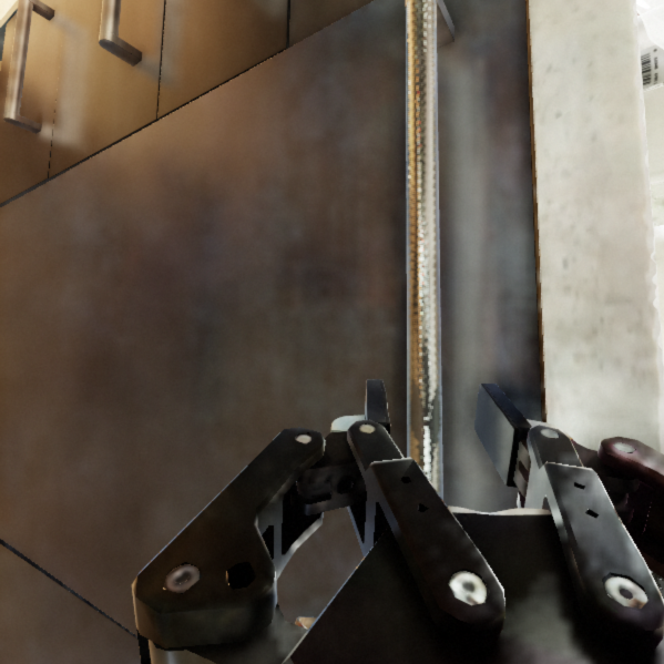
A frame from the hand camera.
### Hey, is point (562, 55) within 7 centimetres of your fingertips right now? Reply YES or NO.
NO.

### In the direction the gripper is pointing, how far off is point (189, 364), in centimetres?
12.4 centimetres along the approach axis.

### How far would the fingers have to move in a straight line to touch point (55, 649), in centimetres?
Approximately 43.5 centimetres.

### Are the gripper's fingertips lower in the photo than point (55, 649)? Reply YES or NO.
NO.

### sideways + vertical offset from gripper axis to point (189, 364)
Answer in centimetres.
It's 15.3 centimetres to the left and 3.1 centimetres down.

